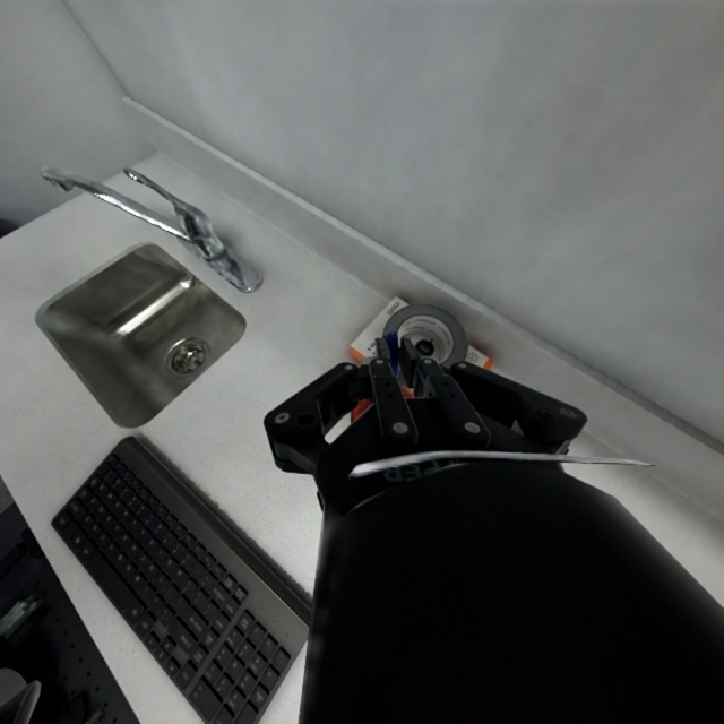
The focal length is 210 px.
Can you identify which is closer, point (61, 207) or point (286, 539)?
point (286, 539)

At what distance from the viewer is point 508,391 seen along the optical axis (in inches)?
3.91

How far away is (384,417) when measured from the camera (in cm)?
7.8

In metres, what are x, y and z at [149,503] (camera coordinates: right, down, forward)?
(-0.288, 0.193, 0.287)

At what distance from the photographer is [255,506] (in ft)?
0.999

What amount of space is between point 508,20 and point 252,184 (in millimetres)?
448

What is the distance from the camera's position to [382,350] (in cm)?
14.5

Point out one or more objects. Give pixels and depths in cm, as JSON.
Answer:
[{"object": "sink", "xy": [187, 358], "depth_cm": 57.8}, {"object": "faucet", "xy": [87, 184], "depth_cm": 34.5}, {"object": "black keyboard", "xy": [195, 637], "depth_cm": 24.8}]

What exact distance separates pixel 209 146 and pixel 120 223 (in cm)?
29.3

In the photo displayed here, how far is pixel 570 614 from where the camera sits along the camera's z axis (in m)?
0.023

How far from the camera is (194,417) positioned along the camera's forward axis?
0.348 m

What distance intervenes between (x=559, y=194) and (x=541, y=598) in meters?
0.262

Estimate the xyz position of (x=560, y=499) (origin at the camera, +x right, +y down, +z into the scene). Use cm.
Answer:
(3.2, 2.2, 3.4)

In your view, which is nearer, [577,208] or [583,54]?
[583,54]

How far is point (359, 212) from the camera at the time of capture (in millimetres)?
320

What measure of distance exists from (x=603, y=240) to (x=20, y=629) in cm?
95.4

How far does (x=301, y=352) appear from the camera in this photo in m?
0.386

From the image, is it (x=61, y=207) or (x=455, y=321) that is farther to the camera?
(x=61, y=207)
